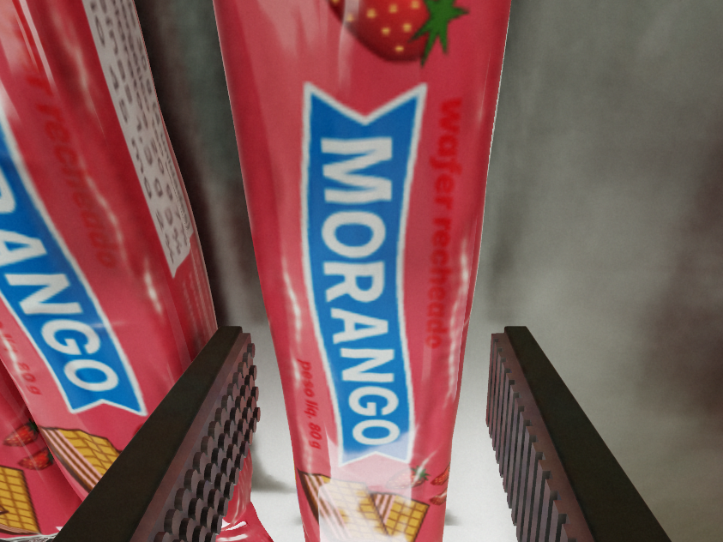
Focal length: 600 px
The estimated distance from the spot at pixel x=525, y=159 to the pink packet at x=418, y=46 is 5 centimeters.
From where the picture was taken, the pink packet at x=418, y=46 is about 8 centimeters away.
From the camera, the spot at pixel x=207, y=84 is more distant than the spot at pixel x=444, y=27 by 3 centimeters.
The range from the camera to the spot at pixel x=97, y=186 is 10 centimeters.
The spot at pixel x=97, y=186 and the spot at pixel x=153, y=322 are 3 centimeters apart.
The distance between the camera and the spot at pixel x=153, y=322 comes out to 12 centimeters.
